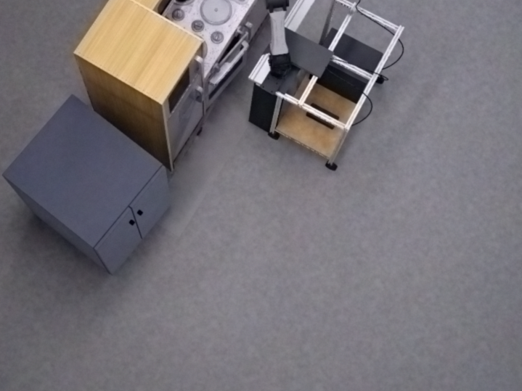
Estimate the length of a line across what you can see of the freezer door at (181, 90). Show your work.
True span ~ 26.7 cm
Opposite edges: (165, 115), (202, 58)
Span in the image = sqrt((202 - 165)**2 + (115 - 58)**2) = 68 px
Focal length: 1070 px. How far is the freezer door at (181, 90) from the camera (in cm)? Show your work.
Depth = focal length * true span / span in the image = 1070 * 26.7 / 68 = 420.1 cm
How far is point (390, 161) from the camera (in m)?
4.950
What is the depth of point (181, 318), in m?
4.746
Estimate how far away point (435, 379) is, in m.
4.695
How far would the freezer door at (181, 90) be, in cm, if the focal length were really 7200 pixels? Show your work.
Depth = focal length * true span / span in the image = 7200 * 26.7 / 68 = 2827.1 cm
